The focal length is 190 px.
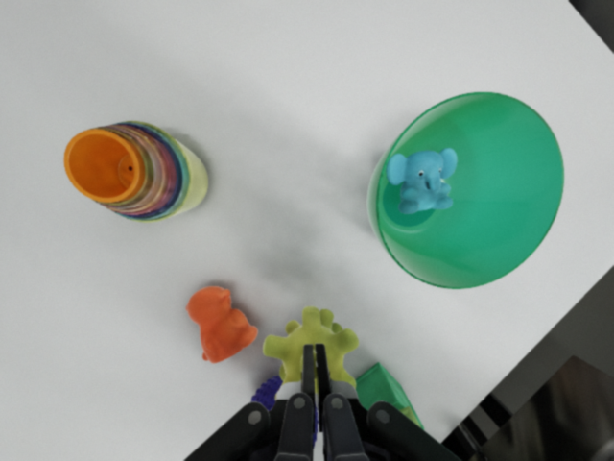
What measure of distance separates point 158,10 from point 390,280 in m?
0.39

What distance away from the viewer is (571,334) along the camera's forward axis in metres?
1.16

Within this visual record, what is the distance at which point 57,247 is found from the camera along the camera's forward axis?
0.724 feet

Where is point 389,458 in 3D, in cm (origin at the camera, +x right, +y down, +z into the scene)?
(3.1, 8.6, 7.2)

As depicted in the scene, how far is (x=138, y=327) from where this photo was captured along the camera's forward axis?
0.791 feet

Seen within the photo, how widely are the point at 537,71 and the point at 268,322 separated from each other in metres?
0.43

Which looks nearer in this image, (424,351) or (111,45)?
(111,45)

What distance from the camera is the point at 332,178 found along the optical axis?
8.73 inches

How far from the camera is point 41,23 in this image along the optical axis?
0.608ft

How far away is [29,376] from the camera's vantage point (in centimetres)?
24.6

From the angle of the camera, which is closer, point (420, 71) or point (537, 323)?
point (420, 71)

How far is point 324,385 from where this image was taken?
94mm

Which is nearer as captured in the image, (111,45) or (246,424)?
(246,424)

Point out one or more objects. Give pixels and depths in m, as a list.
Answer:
- orange animal toy (222, 339): 0.201 m
- orange cup (102, 165): 0.151 m
- rainbow stacking cups (197, 172): 0.183 m
- blue animal toy (419, 176): 0.191 m

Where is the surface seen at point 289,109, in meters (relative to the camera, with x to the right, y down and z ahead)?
(-0.019, -0.132, 0.208)

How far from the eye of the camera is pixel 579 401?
0.23 m

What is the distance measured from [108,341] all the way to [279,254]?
9.73 inches

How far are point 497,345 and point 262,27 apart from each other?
1.619 ft
